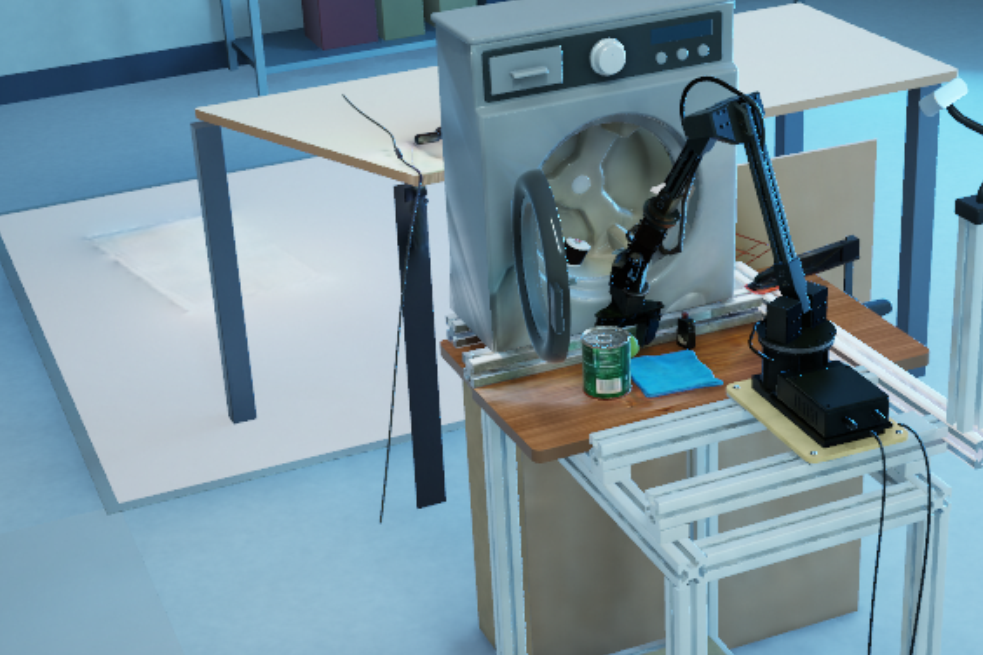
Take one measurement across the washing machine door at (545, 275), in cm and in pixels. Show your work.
Physical size ≈ 24.3 cm
Edge pixels: (530, 169), (558, 362)
Apparent size = sqrt((558 - 530)^2 + (362 - 169)^2) = 195 px
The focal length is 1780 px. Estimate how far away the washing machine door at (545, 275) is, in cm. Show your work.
Depth = focal length * physical size / apparent size = 1780 * 24.3 / 195 = 221.8 cm
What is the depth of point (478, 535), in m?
3.09
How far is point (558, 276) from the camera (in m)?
2.15
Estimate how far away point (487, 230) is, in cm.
238.0
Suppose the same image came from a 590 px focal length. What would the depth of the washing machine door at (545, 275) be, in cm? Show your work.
Depth = focal length * physical size / apparent size = 590 * 24.3 / 195 = 73.5 cm
